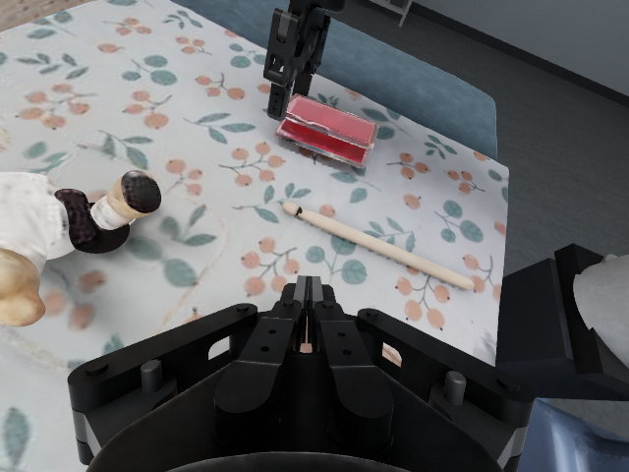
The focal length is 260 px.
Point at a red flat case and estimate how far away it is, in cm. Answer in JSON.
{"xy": [300, 126], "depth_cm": 35.9}
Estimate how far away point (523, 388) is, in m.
0.072
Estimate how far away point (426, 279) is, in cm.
31.5
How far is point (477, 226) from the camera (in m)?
0.378
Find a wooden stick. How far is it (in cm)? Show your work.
Position in the image: (415, 263)
Endpoints: (282, 204), (473, 286)
Size in the image = sqrt((473 - 282)^2 + (286 - 204)^2) = 208 px
Physical size: about 24.2 cm
Depth = focal length * physical size / size in the image = 260 * 24.2 / 208 = 30.2 cm
